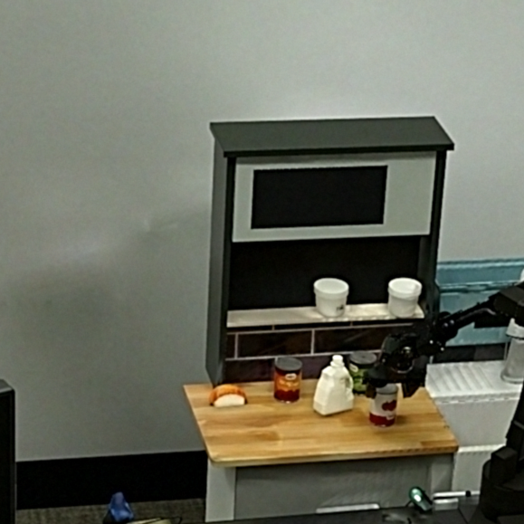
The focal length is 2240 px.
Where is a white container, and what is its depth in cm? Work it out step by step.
Pixel: (335, 302)
Opposite edges: (331, 278), (331, 317)
Apparent span = 317 - 278 = 39 px
True span ≈ 6.5 cm
Distance = focal length * true span / apparent span = 2240 * 6.5 / 39 = 373.3 cm
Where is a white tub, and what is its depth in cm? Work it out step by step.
Pixel: (405, 304)
Opposite edges: (404, 278), (404, 317)
Apparent span = 317 - 278 = 39 px
True span ≈ 6.5 cm
Distance = focal length * true span / apparent span = 2240 * 6.5 / 39 = 373.3 cm
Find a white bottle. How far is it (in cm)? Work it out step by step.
Pixel: (334, 380)
Opposite edges: (332, 413), (335, 369)
Apparent span = sqrt((335 - 332)^2 + (413 - 369)^2) = 44 px
True span ≈ 7.3 cm
Distance = focal length * true span / apparent span = 2240 * 7.3 / 44 = 371.6 cm
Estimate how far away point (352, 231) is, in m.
3.51
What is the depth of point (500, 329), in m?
3.70
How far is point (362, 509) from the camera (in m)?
3.37
